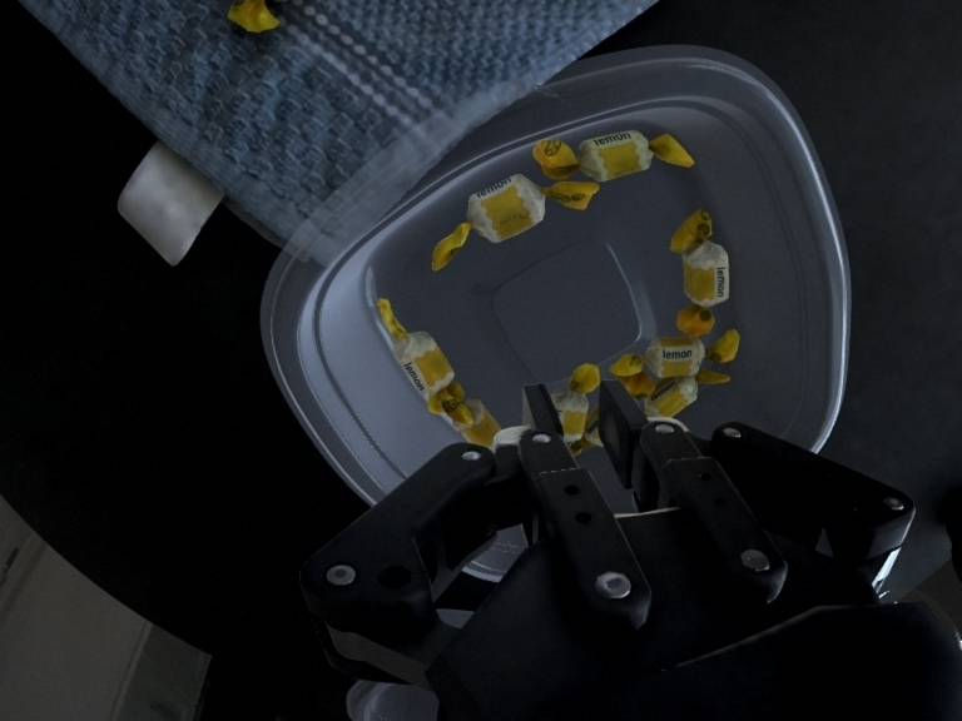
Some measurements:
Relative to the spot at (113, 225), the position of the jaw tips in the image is lower.
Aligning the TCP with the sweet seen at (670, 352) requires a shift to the right.
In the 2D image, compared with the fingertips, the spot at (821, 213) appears higher.
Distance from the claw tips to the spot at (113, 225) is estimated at 7.8 inches.
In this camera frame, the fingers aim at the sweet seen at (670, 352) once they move up.
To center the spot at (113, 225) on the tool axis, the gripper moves 7.2 inches to the left and 2.8 inches up.
